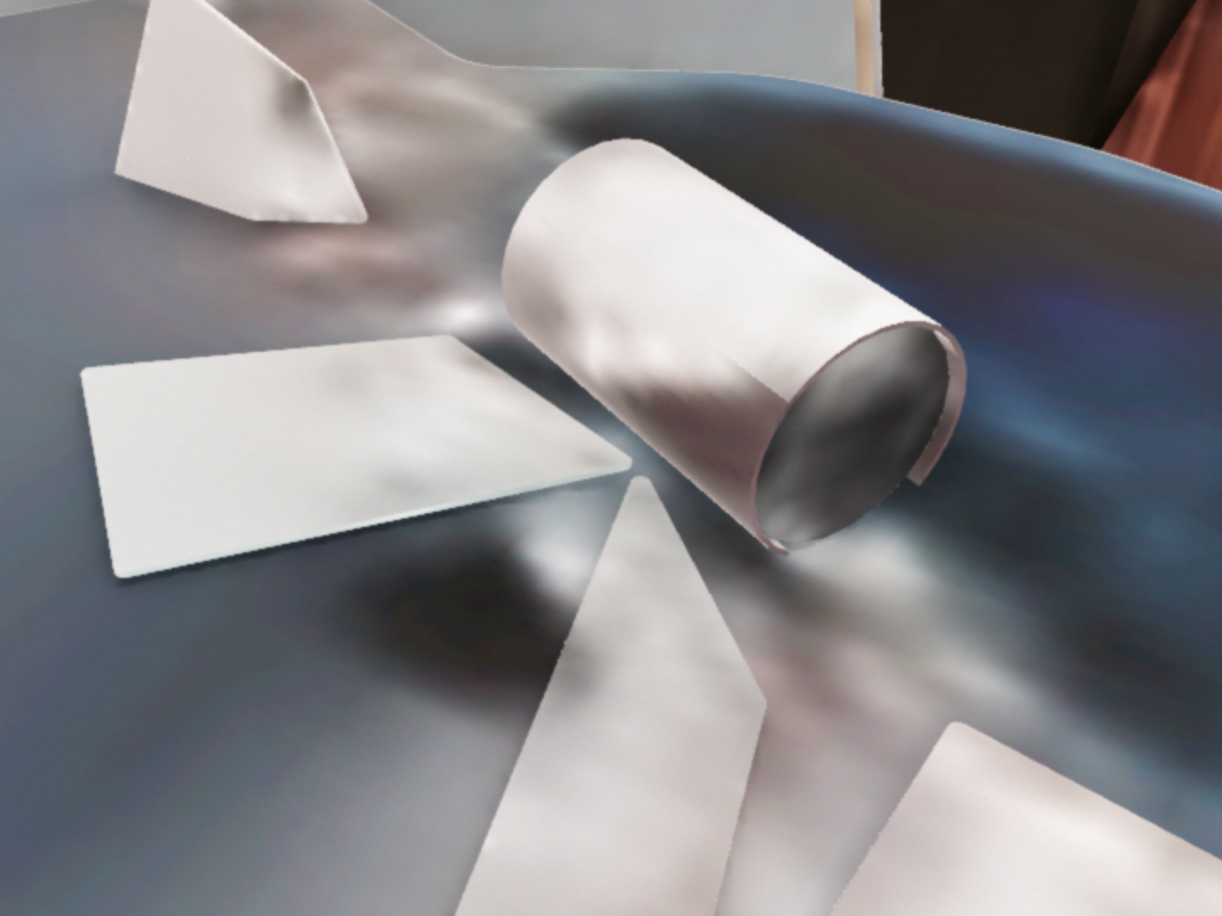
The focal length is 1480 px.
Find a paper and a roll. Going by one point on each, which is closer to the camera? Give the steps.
Paper: at (213, 429), depth ≈ 15.9 cm
Roll: at (799, 432), depth ≈ 13.6 cm
Compare the depths: 13.6 < 15.9
Answer: roll
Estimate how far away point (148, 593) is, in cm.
14.1
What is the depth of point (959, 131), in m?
0.224
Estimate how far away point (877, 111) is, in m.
0.230
